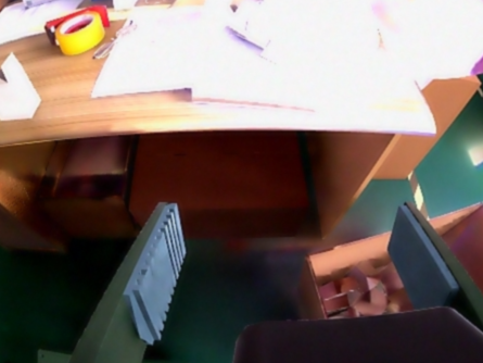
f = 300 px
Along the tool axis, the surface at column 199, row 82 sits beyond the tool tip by 417 mm.
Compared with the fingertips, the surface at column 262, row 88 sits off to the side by 14 mm left.
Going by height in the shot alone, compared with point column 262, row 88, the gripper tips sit lower.
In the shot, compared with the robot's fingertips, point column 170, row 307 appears lower.
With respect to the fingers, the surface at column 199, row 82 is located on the left.
